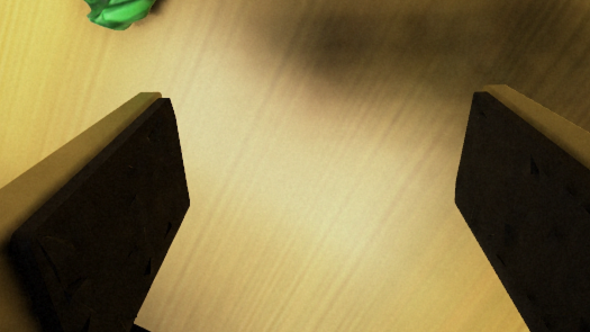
camera range to point column 15, row 57 = 18.0 centimetres.
point column 138, row 232 camera range = 6.0 centimetres.
point column 336, row 254 z distance from camera = 18.9 centimetres.
measured depth of point column 383, row 131 = 17.0 centimetres.
